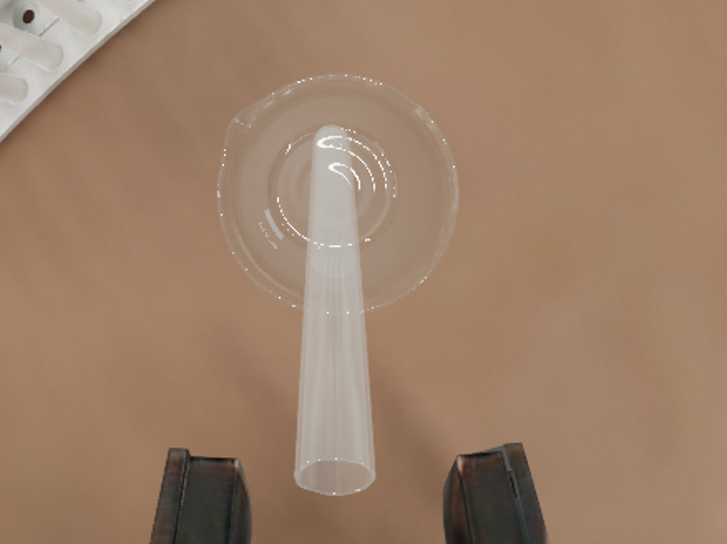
Input: Forward distance along the gripper's axis, fingertips to the spot at x=402, y=370, in mm?
Output: 120 mm.
Input: What's the sideways correction so the jaws line up with the spot at x=78, y=498, in mm?
Output: Left 159 mm.
Input: Is the spot at x=402, y=370 right of the gripper or left of it?
Output: Right.
Input: Sideways adjustment for the translucent test tube at x=344, y=408, in mm?
Output: Left 1 mm.
Input: Does the TCP fall short of the spot at x=78, y=498 after 30 mm along its heading?
Output: Yes.
Input: What is the remaining forward travel for the fingers to reach the translucent test tube at x=344, y=408, in mm?
Output: 9 mm.
